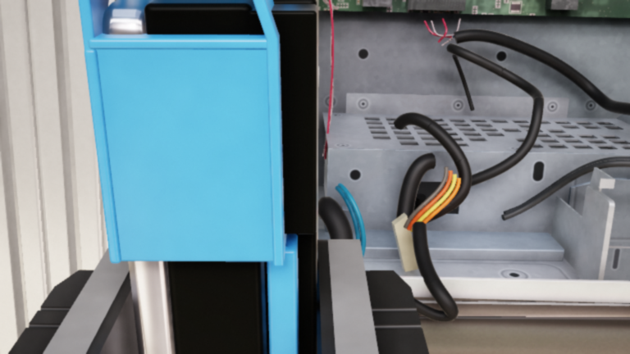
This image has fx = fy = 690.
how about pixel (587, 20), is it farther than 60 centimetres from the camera no
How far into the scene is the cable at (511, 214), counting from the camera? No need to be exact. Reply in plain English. In camera coordinates, the cable at (511, 214) has a depth of 34 centimetres.
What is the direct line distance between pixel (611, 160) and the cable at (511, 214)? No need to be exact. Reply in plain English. The vector from pixel (611, 160) to the cable at (511, 214) has a length of 5 centimetres.
